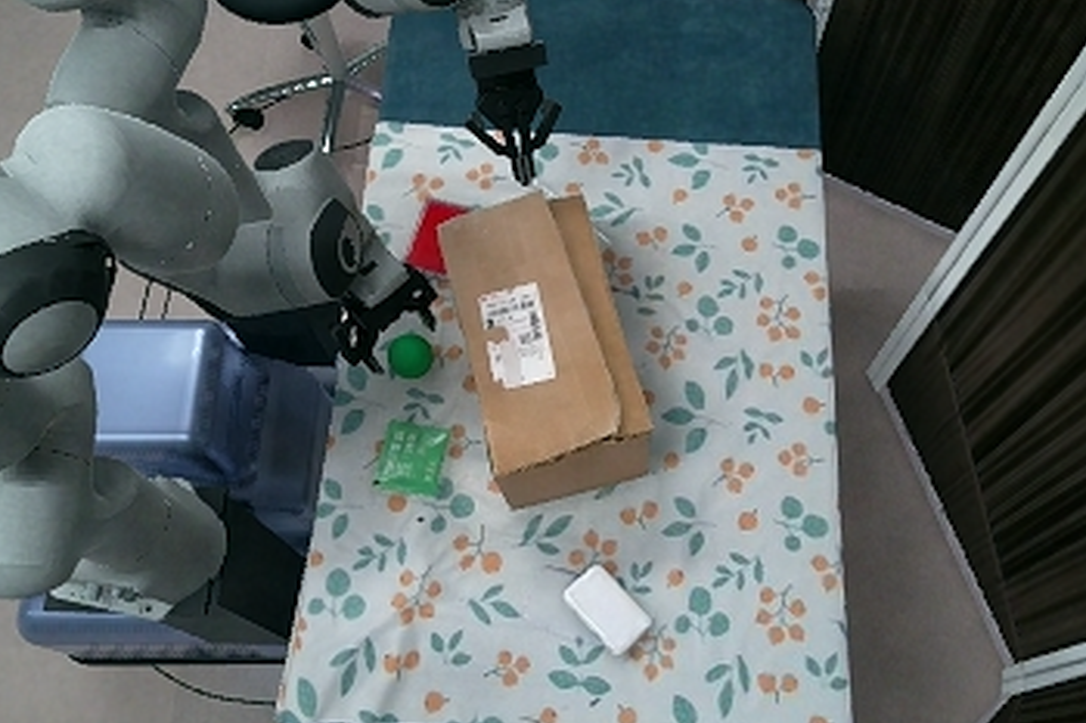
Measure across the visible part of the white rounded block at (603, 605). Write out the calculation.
True size: about 10.9 cm
Endpoints: (578, 577), (635, 641)
Size in the image = sqrt((635 - 578)^2 + (641 - 577)^2) = 86 px
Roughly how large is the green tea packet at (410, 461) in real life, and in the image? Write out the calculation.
True size: about 9.6 cm
Endpoints: (403, 492), (419, 425)
Size in the image = sqrt((419 - 403)^2 + (492 - 425)^2) = 69 px
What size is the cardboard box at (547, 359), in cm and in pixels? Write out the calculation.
True size: about 38.7 cm
Endpoints: (506, 202), (583, 493)
Size in the image = sqrt((583 - 506)^2 + (493 - 202)^2) = 301 px
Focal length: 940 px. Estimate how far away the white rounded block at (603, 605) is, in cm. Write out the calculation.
Distance = focal length * true size / size in the image = 940 * 10.9 / 86 = 119.1 cm
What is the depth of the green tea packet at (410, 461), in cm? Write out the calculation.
Distance = focal length * true size / size in the image = 940 * 9.6 / 69 = 130.8 cm
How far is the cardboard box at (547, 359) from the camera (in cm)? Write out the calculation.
Distance = focal length * true size / size in the image = 940 * 38.7 / 301 = 120.9 cm
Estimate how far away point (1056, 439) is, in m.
1.550
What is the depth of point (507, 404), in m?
1.134
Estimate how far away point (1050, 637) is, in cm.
175.1
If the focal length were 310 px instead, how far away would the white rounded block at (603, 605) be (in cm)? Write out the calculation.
Distance = focal length * true size / size in the image = 310 * 10.9 / 86 = 39.3 cm
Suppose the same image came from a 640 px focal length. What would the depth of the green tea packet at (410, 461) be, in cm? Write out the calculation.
Distance = focal length * true size / size in the image = 640 * 9.6 / 69 = 89.0 cm
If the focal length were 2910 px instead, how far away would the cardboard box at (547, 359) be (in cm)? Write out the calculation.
Distance = focal length * true size / size in the image = 2910 * 38.7 / 301 = 374.1 cm
